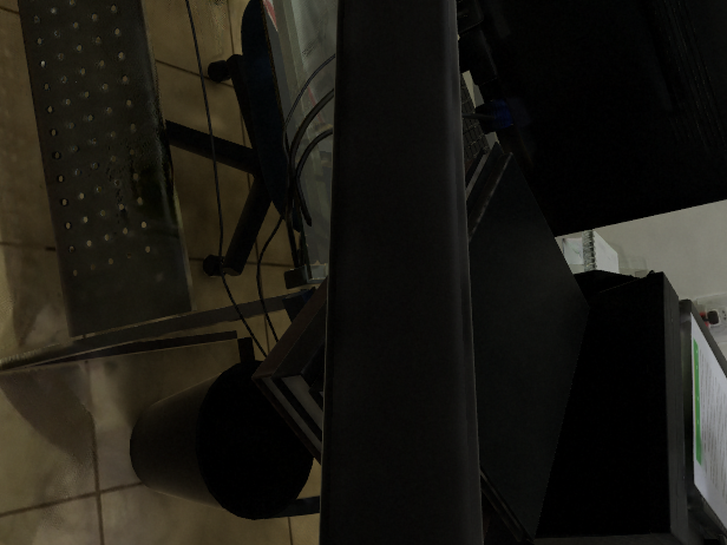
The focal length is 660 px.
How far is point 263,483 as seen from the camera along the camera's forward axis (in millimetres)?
1284

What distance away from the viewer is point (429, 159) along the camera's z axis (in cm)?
7.7

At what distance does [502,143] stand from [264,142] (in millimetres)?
453

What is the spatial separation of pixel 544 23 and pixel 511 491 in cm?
47.0

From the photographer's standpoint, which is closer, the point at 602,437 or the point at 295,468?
the point at 602,437

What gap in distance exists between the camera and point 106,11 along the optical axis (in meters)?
1.037

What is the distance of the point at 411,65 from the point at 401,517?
5.3cm

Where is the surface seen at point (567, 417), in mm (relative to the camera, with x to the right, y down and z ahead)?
(233, 165, 742)

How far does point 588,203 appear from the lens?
2.504ft

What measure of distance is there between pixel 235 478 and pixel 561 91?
3.238ft

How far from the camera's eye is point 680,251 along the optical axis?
1676mm

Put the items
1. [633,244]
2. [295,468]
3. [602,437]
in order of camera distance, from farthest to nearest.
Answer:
[633,244]
[295,468]
[602,437]

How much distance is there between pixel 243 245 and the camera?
4.841 feet

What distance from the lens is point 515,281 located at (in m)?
0.616

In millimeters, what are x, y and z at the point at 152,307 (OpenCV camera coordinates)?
(-310, 53, 987)

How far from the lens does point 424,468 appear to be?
0.063 meters

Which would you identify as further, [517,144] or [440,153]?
[517,144]
